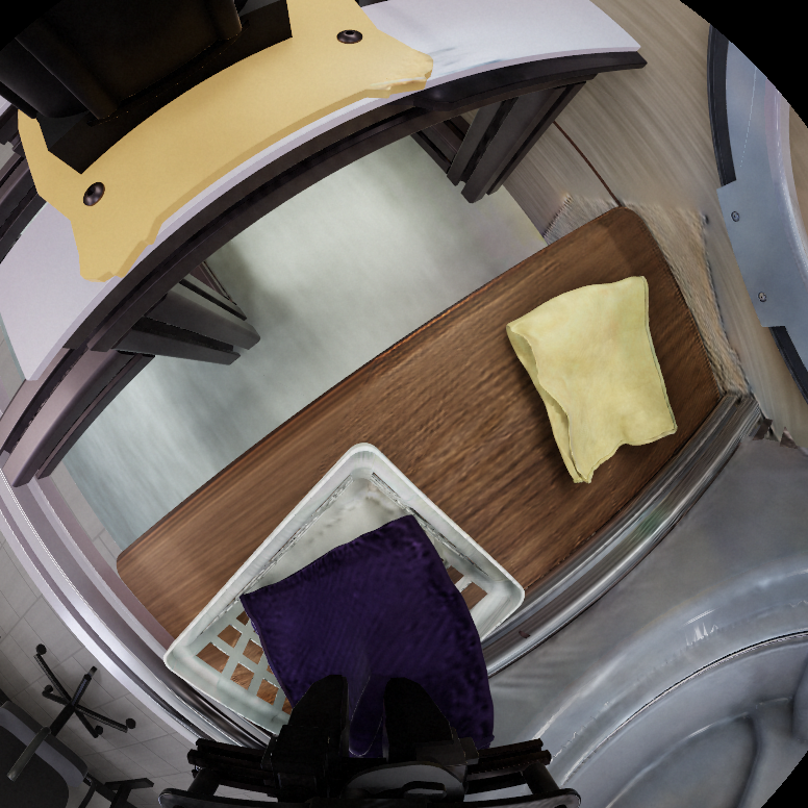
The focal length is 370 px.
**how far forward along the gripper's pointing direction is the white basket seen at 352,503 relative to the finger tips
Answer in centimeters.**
about 7.4 centimeters

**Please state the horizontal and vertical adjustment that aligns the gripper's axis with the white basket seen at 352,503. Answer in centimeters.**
0.8 centimeters to the left; 6.9 centimeters up

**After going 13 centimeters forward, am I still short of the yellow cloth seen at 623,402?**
no

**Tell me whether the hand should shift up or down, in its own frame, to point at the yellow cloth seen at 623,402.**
up

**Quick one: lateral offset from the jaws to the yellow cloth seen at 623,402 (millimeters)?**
151 millimeters to the right

